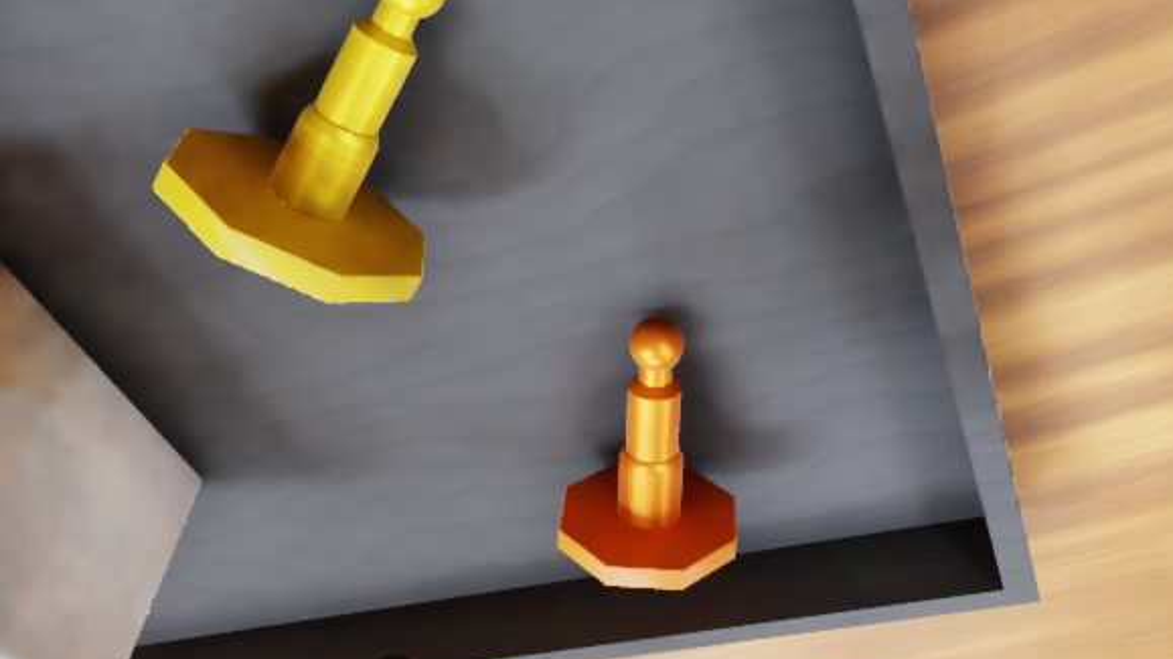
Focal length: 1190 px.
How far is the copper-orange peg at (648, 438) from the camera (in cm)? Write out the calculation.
Real span ≈ 3.0 cm
Edge pixels: (648, 318), (648, 588)
Span in the image = 588 - 318 = 270 px
Depth = focal length * real span / span in the image = 1190 * 3.0 / 270 = 13.2 cm
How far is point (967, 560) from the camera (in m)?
0.15
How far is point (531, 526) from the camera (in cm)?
16.0
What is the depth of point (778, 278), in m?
0.13
